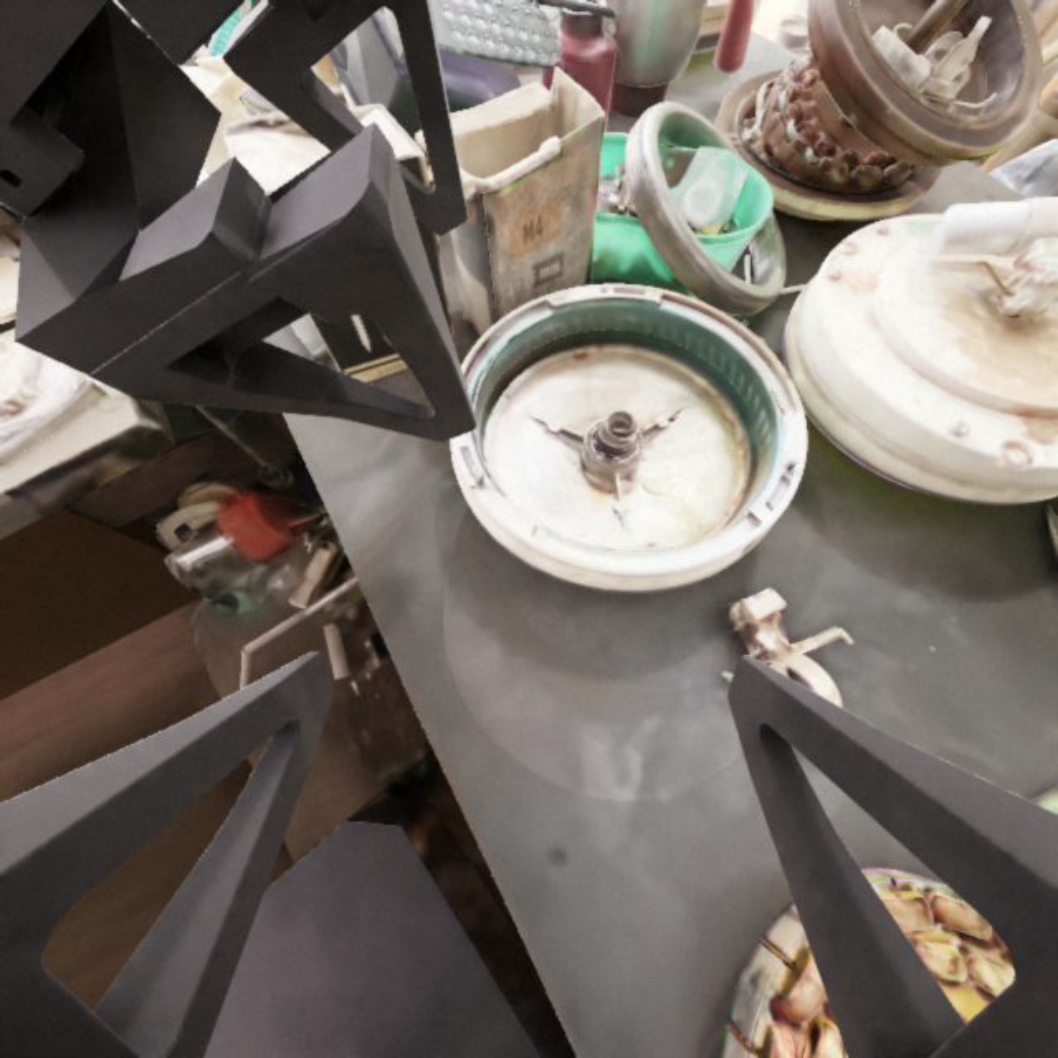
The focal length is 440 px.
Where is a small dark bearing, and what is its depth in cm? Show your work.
Pixel: (614, 425)
Edges: (615, 409), (615, 455)
Size in pixels = 455 − 409 = 46 px
Actual size ≈ 2.7 cm
Depth = focal length × actual size ÷ size in pixels = 440 × 2.7 ÷ 46 = 25.8 cm
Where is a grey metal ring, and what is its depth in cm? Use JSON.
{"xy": [705, 266], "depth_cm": 28.3}
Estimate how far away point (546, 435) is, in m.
0.293
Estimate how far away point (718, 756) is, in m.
0.225
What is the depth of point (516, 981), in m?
0.650
